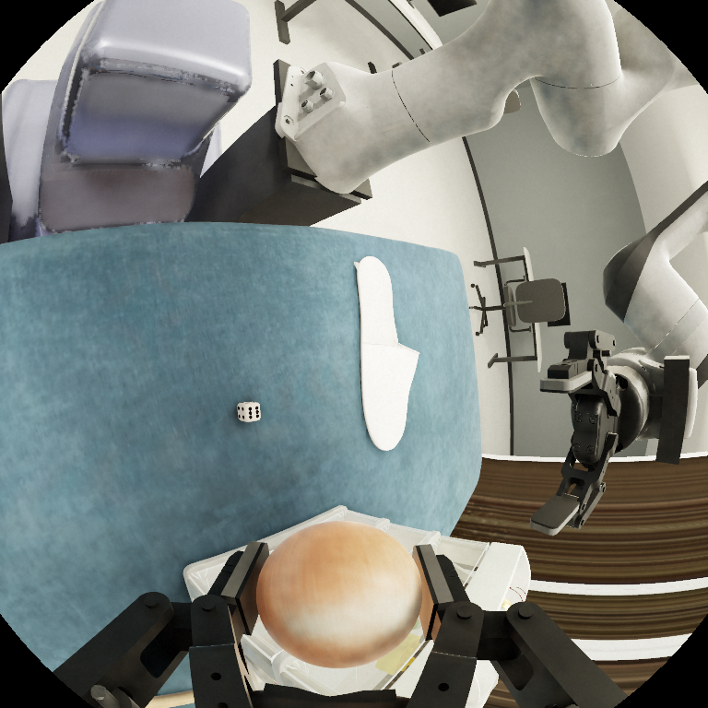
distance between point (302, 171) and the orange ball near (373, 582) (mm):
372
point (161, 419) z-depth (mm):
192
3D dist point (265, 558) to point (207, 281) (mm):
212
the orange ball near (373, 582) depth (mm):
73
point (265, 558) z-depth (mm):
100
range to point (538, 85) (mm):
179
